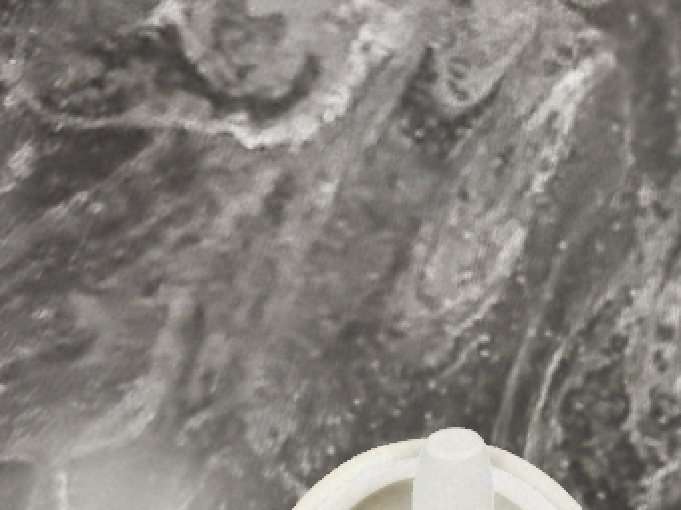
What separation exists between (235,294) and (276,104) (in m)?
0.089

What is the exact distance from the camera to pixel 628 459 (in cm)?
28.6

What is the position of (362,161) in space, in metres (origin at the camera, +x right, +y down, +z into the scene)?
(0.010, -0.039, 0.344)

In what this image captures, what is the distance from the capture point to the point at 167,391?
0.316 meters

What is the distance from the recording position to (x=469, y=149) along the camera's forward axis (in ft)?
1.119

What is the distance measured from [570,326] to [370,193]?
0.327 ft

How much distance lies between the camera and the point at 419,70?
35.8 cm

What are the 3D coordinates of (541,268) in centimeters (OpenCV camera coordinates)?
(8.1, 0.6, 31.8)

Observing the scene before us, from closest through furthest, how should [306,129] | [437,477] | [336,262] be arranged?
1. [437,477]
2. [336,262]
3. [306,129]

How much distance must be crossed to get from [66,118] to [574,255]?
227 millimetres

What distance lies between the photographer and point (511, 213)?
12.92 inches

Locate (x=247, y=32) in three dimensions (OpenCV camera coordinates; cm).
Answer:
(-4.1, -10.0, 37.5)

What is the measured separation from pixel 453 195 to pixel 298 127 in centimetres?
7.4

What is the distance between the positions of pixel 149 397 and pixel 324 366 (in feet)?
0.224

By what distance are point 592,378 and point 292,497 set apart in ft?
0.402

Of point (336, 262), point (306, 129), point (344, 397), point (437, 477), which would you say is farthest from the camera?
point (306, 129)

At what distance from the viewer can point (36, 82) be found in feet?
1.234

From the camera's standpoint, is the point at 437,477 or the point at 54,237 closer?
the point at 437,477

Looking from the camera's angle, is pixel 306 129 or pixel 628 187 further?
pixel 306 129

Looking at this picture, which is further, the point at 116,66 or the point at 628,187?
the point at 116,66

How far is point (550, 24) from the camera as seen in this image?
36.0 cm

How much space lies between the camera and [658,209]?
0.322 meters

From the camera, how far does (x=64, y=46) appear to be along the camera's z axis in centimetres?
38.2
